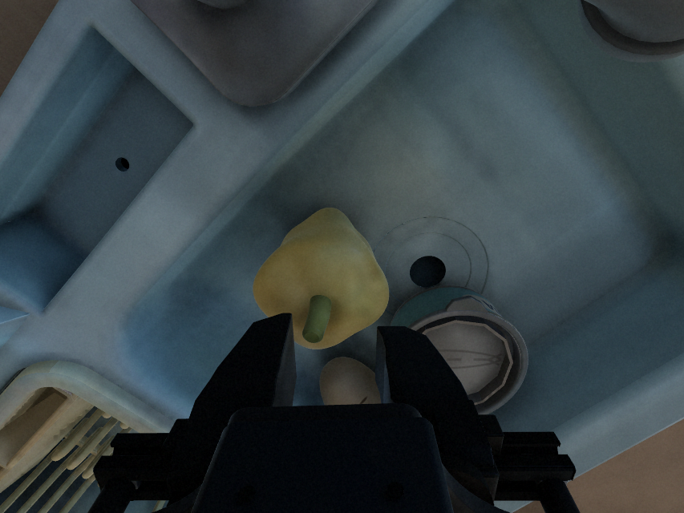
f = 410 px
Relative to the camera, the yellow bell pepper at (327,250) sits at a depth of 13.6 cm.
A string stretched from the yellow bell pepper at (327,250) to pixel (353,108) would measure 6.9 cm.
Along the optical axis, pixel (578,502) is offset behind pixel (122,381) by 17.6 cm.
Looking through the camera, the yellow dish rack at (70,395) is about 16.3 cm away.
The photo places pixel (435,271) at a depth of 23.1 cm.
Pixel (181,171) appears at a camera distance of 12.9 cm.
Pixel (681,111) and the yellow dish rack at (70,395) are 23.9 cm apart.
